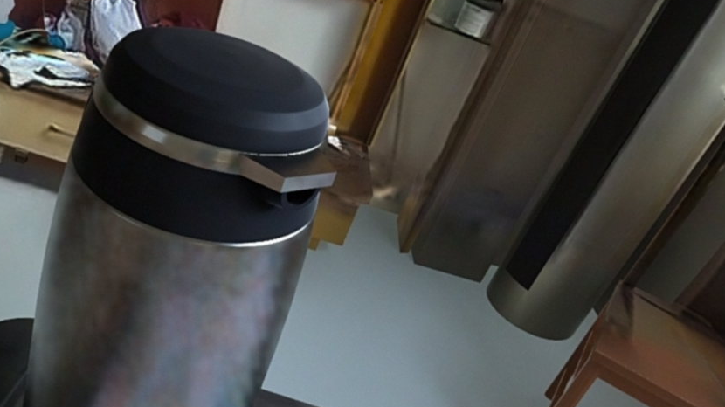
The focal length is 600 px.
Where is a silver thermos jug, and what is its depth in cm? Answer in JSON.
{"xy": [195, 248], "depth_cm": 23.1}
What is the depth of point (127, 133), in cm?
22.3
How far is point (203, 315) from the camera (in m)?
0.246
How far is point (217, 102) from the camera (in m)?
0.216
